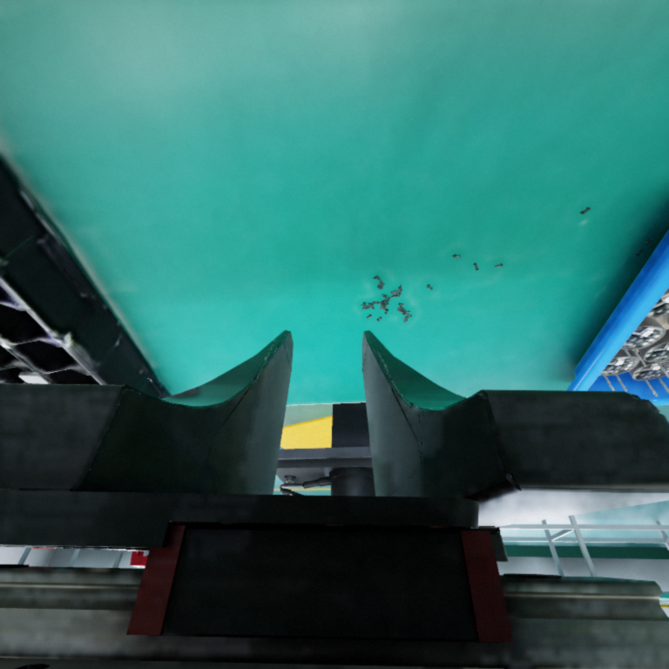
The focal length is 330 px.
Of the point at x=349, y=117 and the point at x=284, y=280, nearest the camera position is the point at x=349, y=117.
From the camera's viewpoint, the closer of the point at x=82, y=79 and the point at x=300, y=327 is the point at x=82, y=79.
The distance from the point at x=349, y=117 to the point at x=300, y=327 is 137 millimeters.
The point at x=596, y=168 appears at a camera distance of 149 millimeters.
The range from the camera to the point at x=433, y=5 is 111 millimeters.
